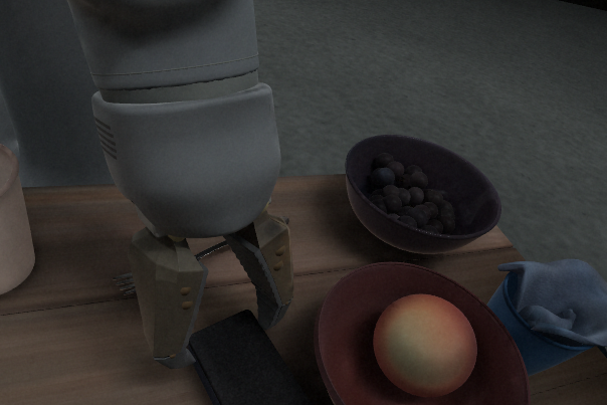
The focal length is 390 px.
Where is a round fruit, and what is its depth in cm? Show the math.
Pixel: (444, 346)
Edges: (390, 380), (460, 310)
Apparent size = √((460 − 390)² + (380 − 310)²) = 99 px
True size ≈ 7.1 cm
Distance from the camera = focal length × true size / apparent size = 390 × 7.1 / 99 = 28.0 cm
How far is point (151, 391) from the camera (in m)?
0.28
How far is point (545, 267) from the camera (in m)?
0.31
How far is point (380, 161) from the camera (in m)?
0.44
